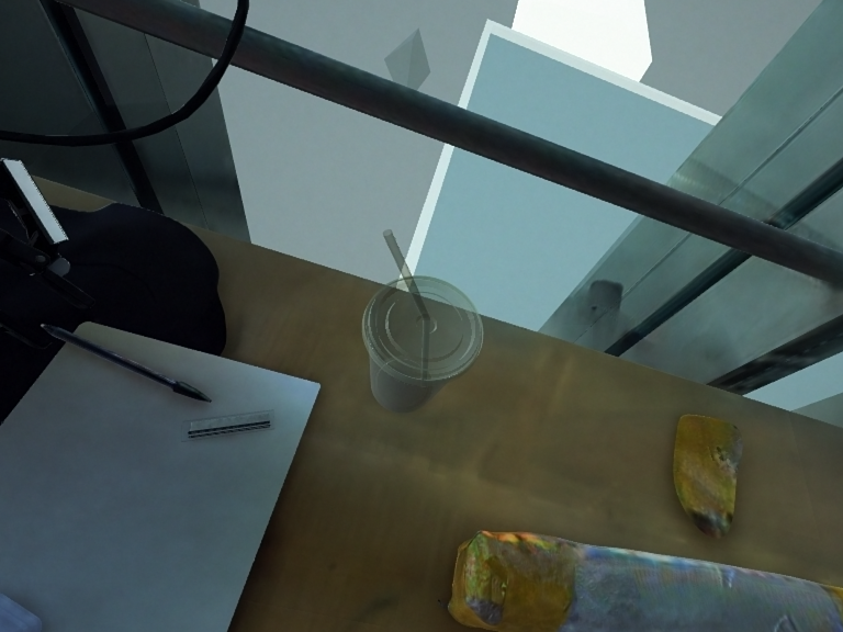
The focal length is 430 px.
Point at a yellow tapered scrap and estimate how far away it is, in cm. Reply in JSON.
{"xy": [709, 503], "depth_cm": 45.2}
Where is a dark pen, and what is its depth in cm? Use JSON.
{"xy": [74, 340], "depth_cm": 34.9}
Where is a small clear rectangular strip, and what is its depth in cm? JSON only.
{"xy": [212, 428], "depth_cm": 35.2}
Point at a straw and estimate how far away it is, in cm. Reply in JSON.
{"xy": [416, 296], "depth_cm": 31.9}
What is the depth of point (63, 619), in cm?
27.7
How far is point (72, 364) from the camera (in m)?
0.346
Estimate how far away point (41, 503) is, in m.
0.300
